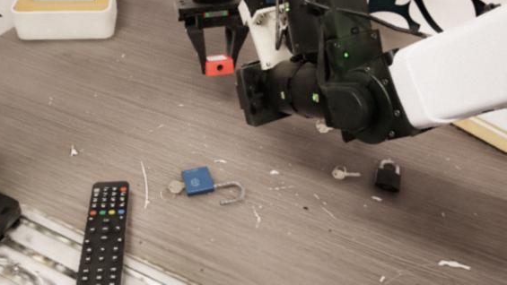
> The black padlock at <387, 177> — how wide is it in reality? A rough figure will do. Reply in plain English.
The black padlock at <387, 177> measures 0.03 metres across.
> Compute the norm of the vector from the tissue box at <80, 23> to the black remote control at <103, 269>. A rough figure will do. Reply in plain English.
The vector from the tissue box at <80, 23> to the black remote control at <103, 269> has a length of 0.50 metres.
> What is the distance between the camera and the blue padlock at <197, 176>? A rough figure will do. Reply in plain English.
In this image, the depth of the blue padlock at <197, 176> is roughly 0.58 metres.
> The black padlock at <387, 177> to the blue padlock at <197, 176>, how far? A rough figure will do. Reply in plain English.
The actual distance between the black padlock at <387, 177> and the blue padlock at <197, 176> is close to 0.25 metres.
